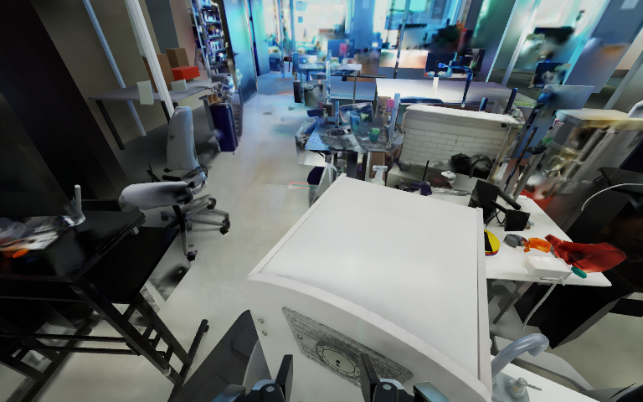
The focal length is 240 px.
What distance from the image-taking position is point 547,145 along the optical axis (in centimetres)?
118.3

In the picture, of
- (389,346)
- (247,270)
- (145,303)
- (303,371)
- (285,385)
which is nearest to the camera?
(285,385)

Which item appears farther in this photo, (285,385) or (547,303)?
(547,303)

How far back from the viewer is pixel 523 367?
132.9 centimetres

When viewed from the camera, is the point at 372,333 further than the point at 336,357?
No

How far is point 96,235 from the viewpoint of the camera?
2.627 ft

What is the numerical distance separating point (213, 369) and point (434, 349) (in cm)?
120.4

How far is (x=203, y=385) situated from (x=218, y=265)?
949 mm

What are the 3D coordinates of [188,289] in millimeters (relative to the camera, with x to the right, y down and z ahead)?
(-932, 620, 1702)

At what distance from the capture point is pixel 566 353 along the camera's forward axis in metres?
1.386

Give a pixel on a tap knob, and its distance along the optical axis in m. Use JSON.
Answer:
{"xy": [511, 388], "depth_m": 0.483}

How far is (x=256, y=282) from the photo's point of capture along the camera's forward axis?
258 millimetres

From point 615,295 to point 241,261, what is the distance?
2.170m

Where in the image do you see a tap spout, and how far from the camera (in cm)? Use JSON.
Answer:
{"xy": [508, 353], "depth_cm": 44.6}

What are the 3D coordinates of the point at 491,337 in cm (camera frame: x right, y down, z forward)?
(102.1, 82.0, 145.3)

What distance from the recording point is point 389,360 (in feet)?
0.701

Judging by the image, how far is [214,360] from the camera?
1.087m

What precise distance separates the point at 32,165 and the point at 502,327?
226.8cm

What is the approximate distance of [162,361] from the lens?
41.21 inches
